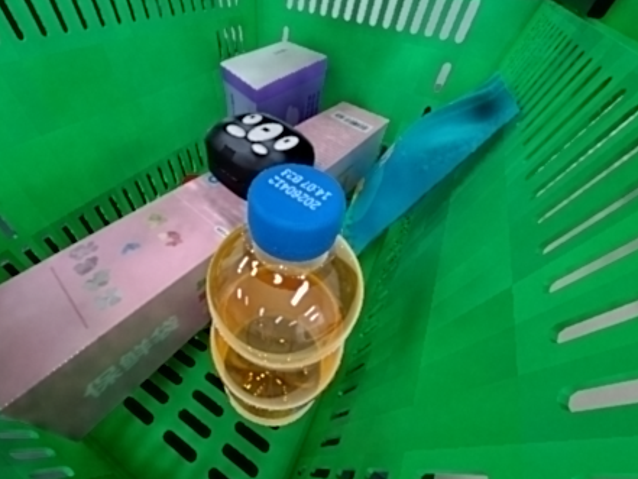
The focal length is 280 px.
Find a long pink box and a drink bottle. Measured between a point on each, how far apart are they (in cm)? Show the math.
Long pink box: at (23, 339), depth ~ 10.0 cm
Drink bottle: at (261, 361), depth ~ 9.1 cm
Gap in the image plane ~ 8.6 cm
Depth gap = 10.0 - 9.1 = 0.9 cm
Distance = sqrt(gap in the image plane**2 + depth gap**2) = sqrt(8.6**2 + 0.9**2) = 8.6 cm
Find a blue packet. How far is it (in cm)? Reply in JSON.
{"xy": [470, 120], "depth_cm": 15.7}
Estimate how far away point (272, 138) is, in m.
0.161
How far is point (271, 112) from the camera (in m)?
0.247
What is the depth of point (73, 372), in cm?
10.2
